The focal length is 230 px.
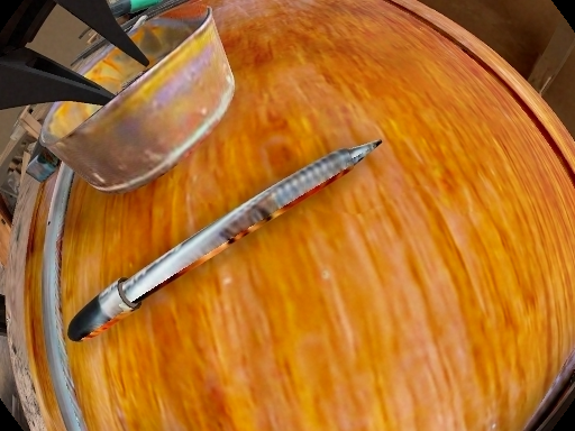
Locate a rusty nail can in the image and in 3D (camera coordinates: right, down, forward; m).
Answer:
(146,146), at (-0.057, -0.028, 0.081)

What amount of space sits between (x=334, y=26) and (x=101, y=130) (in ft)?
0.56

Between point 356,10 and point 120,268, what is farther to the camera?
point 356,10

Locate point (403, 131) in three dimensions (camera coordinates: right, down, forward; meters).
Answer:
(0.051, -0.037, 0.090)

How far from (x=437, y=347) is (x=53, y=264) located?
0.598ft

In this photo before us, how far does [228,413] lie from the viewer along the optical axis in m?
0.06

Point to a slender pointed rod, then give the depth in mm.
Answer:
[227, 227], 72 mm

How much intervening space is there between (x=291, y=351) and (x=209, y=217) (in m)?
0.06

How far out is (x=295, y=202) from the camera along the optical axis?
7.7cm

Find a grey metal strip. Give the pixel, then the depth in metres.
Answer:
(56, 219), 0.093 metres

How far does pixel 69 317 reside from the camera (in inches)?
2.96

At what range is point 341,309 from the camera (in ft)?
0.22

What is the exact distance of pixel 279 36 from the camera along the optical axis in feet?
0.45

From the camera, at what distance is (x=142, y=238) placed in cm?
8.6

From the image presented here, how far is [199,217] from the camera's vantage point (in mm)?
86

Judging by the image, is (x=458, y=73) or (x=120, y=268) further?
(x=458, y=73)

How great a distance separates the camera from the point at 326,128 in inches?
3.73

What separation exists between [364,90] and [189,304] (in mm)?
123

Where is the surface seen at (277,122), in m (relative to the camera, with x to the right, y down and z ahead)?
(-0.004, -0.041, 0.099)

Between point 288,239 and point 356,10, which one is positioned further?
point 356,10
